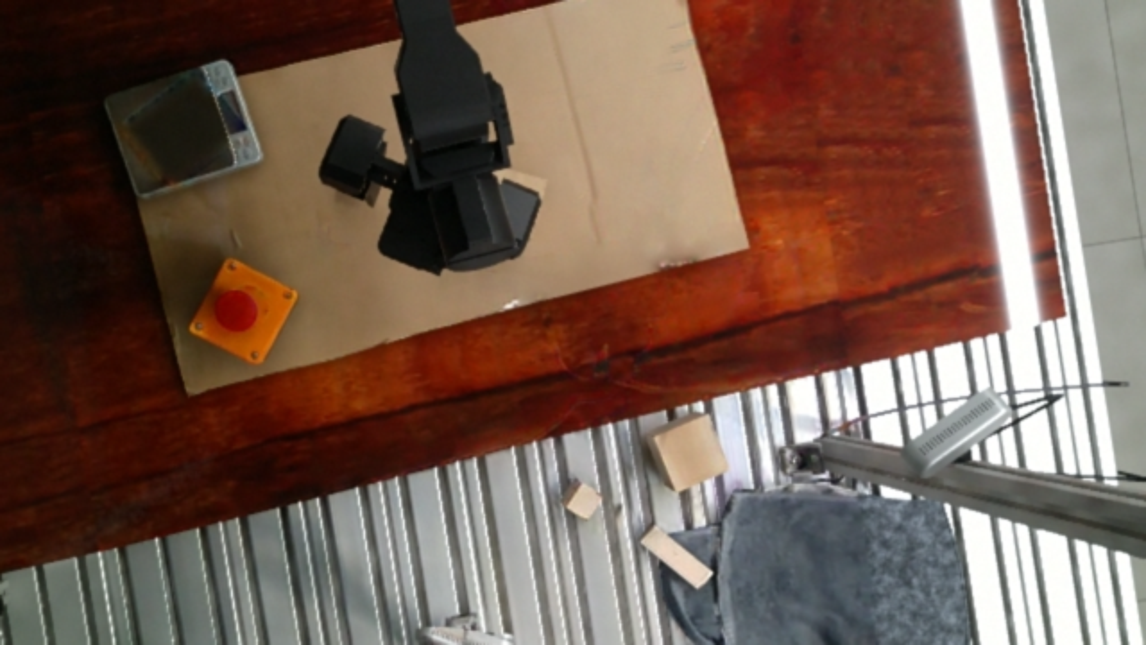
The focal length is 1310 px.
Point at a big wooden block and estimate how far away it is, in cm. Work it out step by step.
Location: (695, 461)
Edges: (674, 419), (700, 483)
Size in the image = √((700 - 674)² + (483 - 419)²) = 69 px
Real size ≈ 7.0 cm
Depth = focal length · real size / size in the image = 1310 · 7.0 / 69 = 132.9 cm
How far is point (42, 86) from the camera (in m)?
1.278
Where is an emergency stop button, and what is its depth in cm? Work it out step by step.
Location: (235, 310)
Edges: (225, 349), (264, 274)
Size in the image = √((264 - 225)² + (349 - 274)²) = 85 px
Real size ≈ 7.9 cm
Depth = focal length · real size / size in the image = 1310 · 7.9 / 85 = 121.8 cm
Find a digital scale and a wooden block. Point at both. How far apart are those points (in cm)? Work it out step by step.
Digital scale: at (151, 120), depth ≈ 126.4 cm
Wooden block: at (674, 550), depth ≈ 132.2 cm
Gap across the image ≈ 66.2 cm
Depth gap = 132.2 - 126.4 = 5.8 cm
Straight-line distance = √(gap across the image² + depth gap²) = √(66.2² + 5.8²) = 66.5 cm
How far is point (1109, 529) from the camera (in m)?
0.787
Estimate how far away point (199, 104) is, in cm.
126.9
